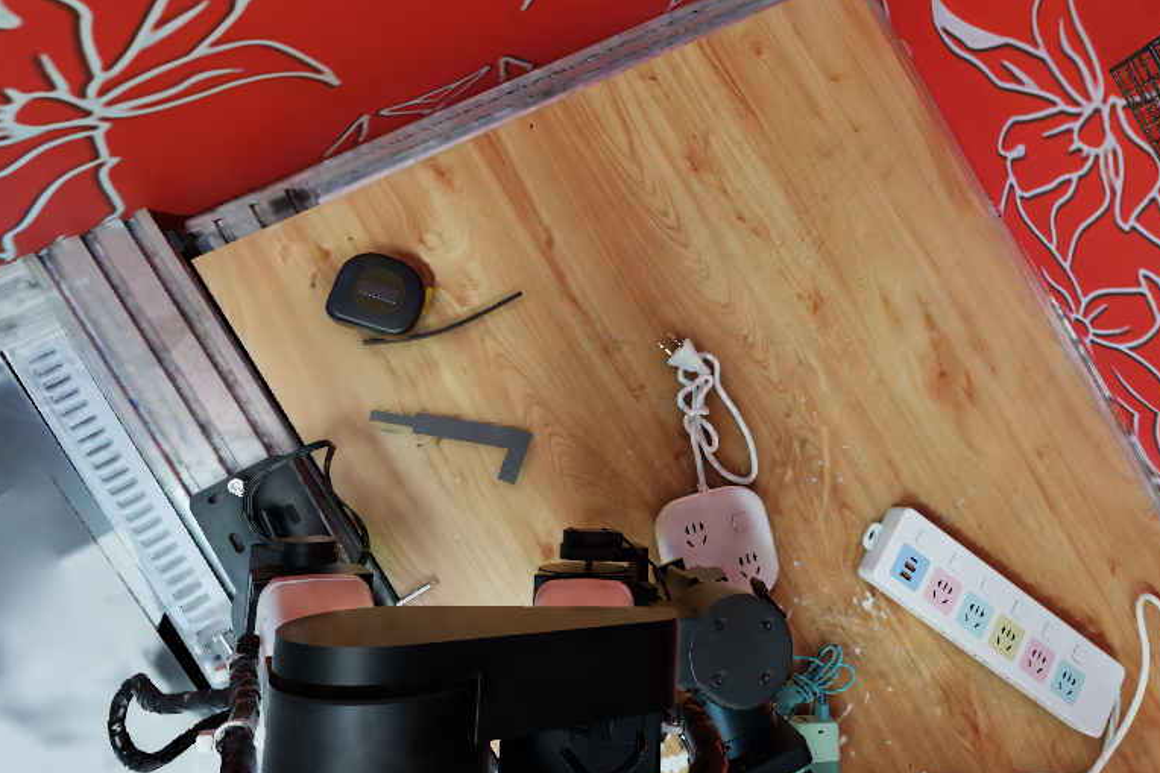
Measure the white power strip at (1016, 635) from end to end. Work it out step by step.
True span ≈ 31.1 cm
Edge pixels: (867, 528), (1112, 704)
Span in the image = √((1112 - 867)² + (704 - 528)²) = 302 px
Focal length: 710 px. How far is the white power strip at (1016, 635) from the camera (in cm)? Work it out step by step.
Depth = focal length × true span / span in the image = 710 × 31.1 / 302 = 73.1 cm
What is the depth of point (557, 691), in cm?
21.3
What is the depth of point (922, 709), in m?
0.686
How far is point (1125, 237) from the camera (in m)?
0.710
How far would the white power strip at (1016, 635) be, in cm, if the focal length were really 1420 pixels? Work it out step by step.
Depth = focal length × true span / span in the image = 1420 × 31.1 / 302 = 146.2 cm
